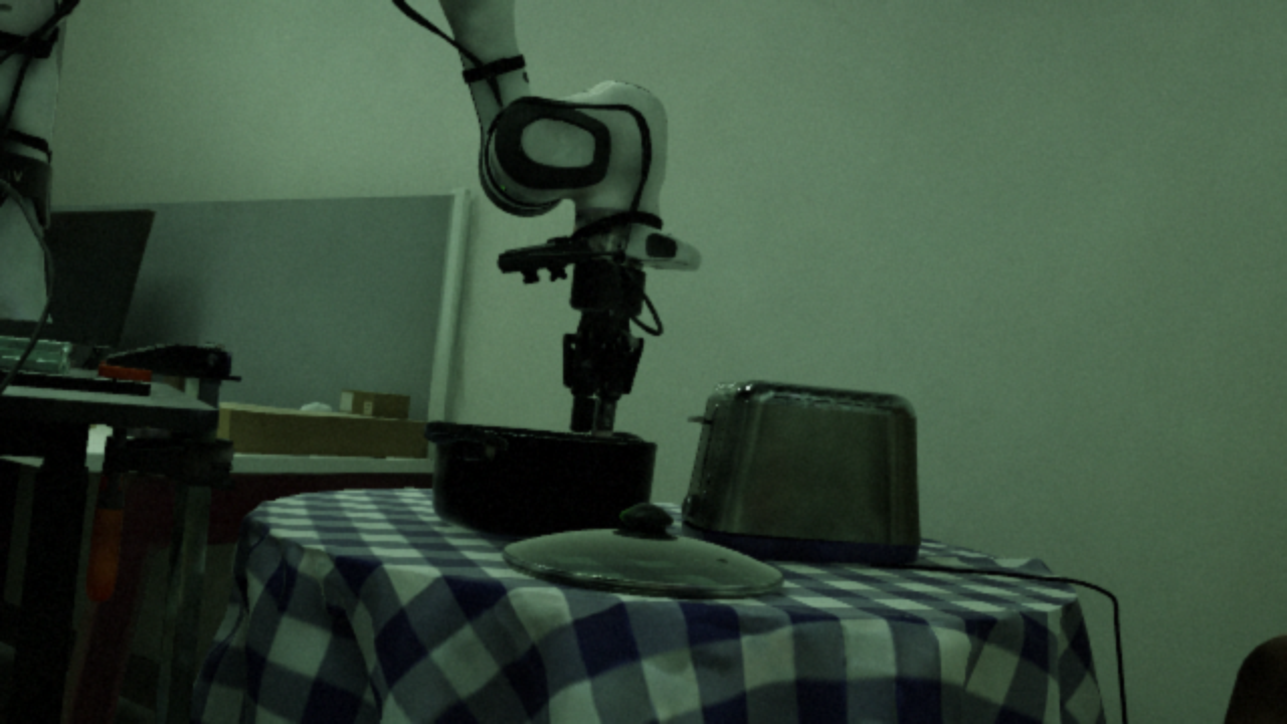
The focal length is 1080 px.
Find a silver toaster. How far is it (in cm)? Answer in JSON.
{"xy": [765, 467], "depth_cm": 111.7}
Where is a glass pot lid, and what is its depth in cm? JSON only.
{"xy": [668, 558], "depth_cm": 87.7}
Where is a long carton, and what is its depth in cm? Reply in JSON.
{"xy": [316, 437], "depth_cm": 201.1}
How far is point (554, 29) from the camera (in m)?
2.168
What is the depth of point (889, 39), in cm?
173.1
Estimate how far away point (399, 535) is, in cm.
104.7
